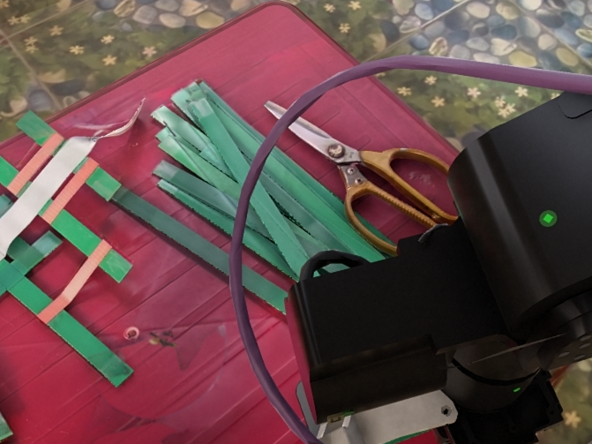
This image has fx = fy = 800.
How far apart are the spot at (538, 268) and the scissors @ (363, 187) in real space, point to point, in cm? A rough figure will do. They're about 40 cm apart.
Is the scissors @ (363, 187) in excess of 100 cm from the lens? no
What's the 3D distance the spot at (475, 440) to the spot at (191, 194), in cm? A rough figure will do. Approximately 34 cm.
